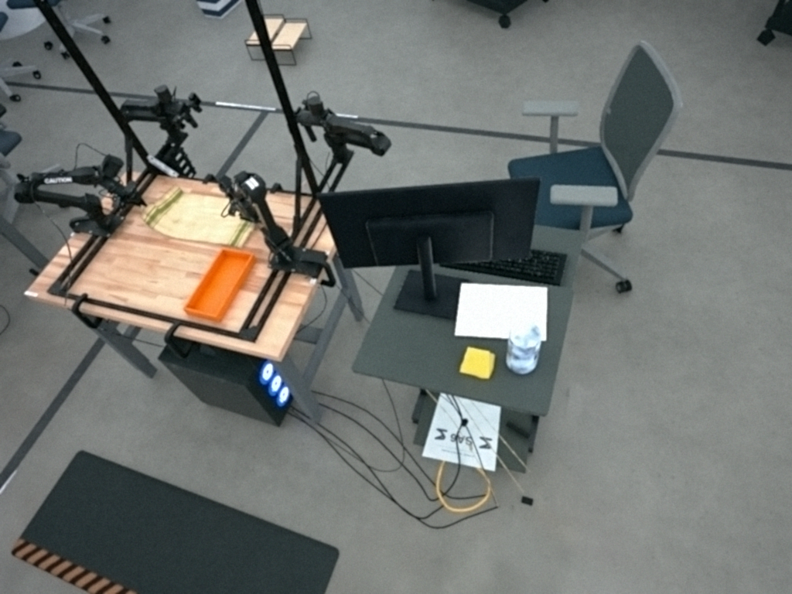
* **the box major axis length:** 32 centimeters
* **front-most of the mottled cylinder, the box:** The mottled cylinder
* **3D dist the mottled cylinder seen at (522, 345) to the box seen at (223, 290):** 123 centimeters
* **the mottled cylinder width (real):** 9 centimeters
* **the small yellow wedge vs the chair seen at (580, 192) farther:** The chair
